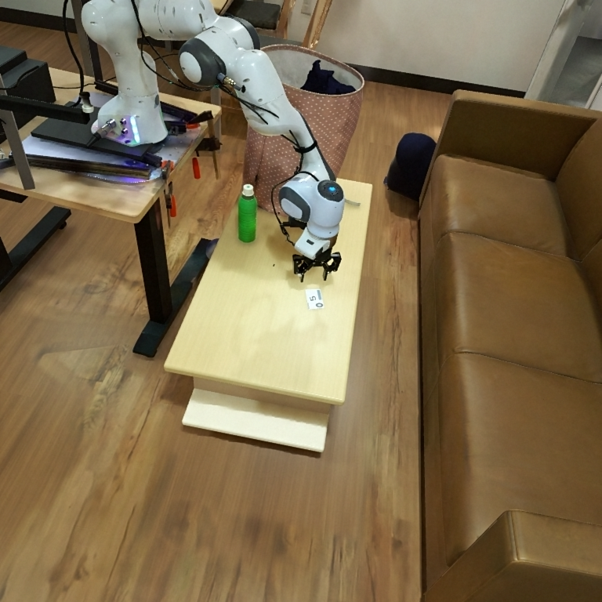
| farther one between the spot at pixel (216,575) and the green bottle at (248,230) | The green bottle at (248,230) |
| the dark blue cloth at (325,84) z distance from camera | 166 centimeters |
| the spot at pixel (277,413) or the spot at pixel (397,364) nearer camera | The spot at pixel (277,413) |
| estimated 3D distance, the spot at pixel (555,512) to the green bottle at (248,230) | 119 centimeters |
